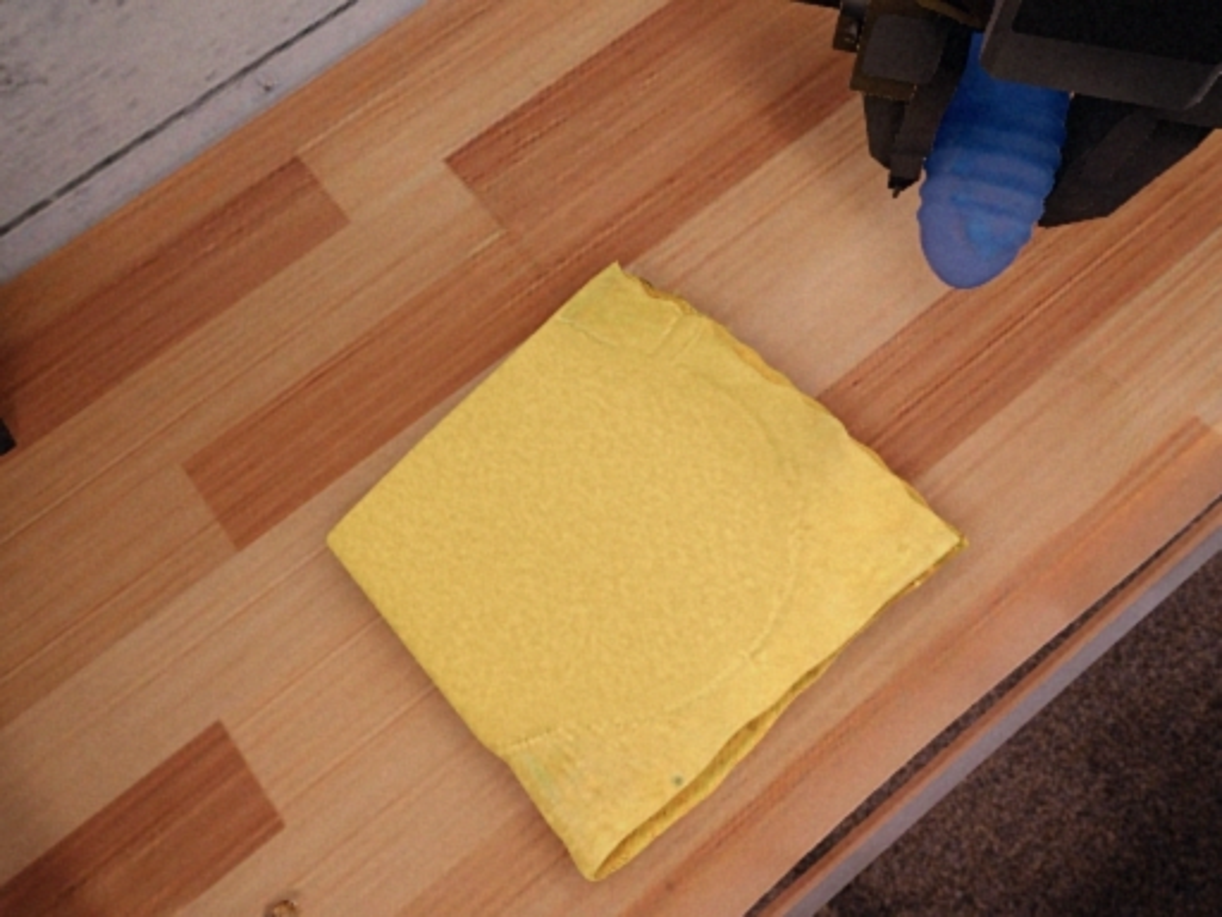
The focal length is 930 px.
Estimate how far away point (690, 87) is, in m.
0.260
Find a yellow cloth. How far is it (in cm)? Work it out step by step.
Location: (607, 645)
Endpoints: (460, 718), (799, 391)
Apparent size = sqrt((799 - 460)^2 + (718 - 391)^2) = 471 px
Actual size: about 10.7 cm
Distance from the camera = focal length * actual size / apparent size = 930 * 10.7 / 471 = 21.1 cm
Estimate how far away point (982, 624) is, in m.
0.209
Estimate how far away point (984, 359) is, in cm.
22.9
